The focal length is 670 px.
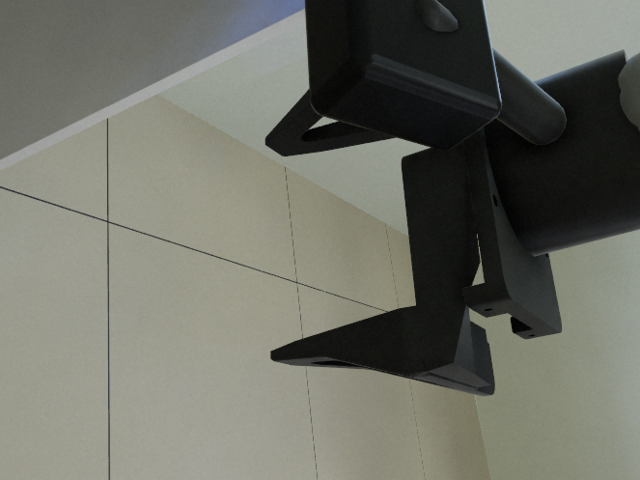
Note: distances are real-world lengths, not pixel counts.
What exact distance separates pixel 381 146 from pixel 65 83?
1.19m

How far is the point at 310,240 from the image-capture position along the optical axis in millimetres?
1869

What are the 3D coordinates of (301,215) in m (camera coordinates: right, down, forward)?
(-0.048, -0.066, 1.867)

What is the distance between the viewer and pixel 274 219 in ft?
5.72

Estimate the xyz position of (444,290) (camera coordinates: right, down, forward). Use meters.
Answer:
(0.037, 0.015, 0.196)

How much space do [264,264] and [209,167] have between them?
263mm

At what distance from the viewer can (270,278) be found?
65.12 inches

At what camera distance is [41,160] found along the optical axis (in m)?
1.18

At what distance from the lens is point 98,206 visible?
125.9 cm

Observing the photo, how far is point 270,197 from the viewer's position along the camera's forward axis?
1.76 meters

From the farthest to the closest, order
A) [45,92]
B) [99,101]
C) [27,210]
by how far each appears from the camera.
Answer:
[27,210] → [45,92] → [99,101]

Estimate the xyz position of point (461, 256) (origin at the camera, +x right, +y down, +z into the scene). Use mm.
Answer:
(42, 5, 197)

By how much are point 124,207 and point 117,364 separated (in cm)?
30.1

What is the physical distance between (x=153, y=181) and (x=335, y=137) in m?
1.17

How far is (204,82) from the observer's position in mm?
1465

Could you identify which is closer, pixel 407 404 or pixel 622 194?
pixel 622 194

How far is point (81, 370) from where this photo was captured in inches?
44.37

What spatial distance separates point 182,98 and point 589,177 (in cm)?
140.8

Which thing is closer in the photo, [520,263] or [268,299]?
[520,263]

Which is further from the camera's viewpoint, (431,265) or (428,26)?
(431,265)

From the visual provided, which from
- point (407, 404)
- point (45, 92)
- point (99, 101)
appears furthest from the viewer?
point (407, 404)

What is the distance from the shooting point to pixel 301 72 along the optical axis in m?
1.46

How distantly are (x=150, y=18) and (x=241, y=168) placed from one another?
103.1 cm
